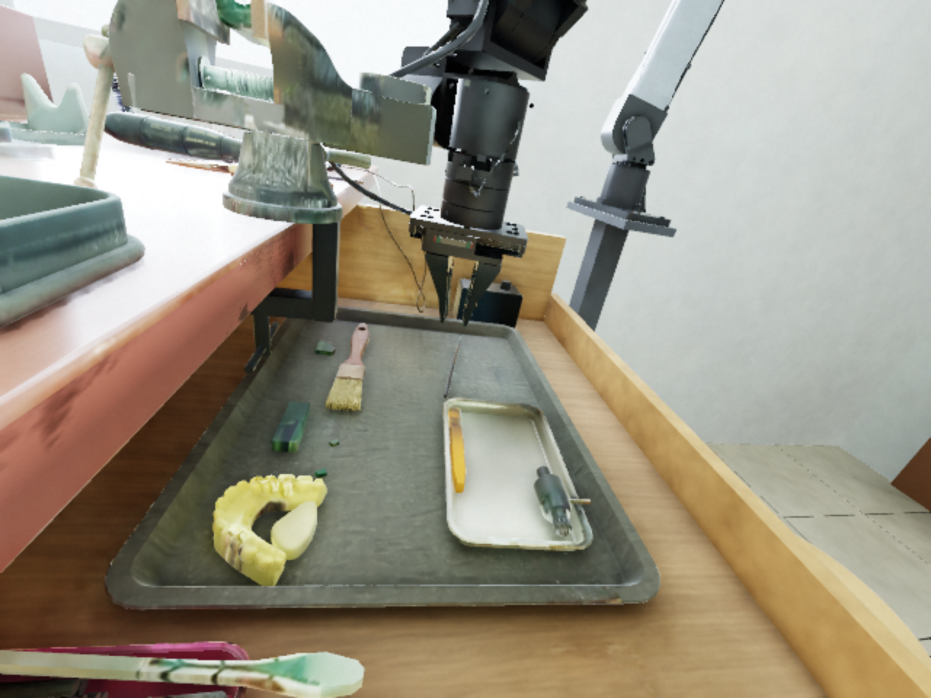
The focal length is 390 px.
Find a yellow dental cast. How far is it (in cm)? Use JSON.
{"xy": [234, 502], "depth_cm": 22.9}
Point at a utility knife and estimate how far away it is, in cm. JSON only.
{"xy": [456, 460], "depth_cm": 29.3}
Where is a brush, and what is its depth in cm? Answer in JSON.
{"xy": [354, 381], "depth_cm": 36.9}
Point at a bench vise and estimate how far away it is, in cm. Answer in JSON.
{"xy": [301, 197], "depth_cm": 21.8}
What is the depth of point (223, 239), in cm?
16.7
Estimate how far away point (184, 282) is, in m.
0.120
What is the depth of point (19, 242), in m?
0.088
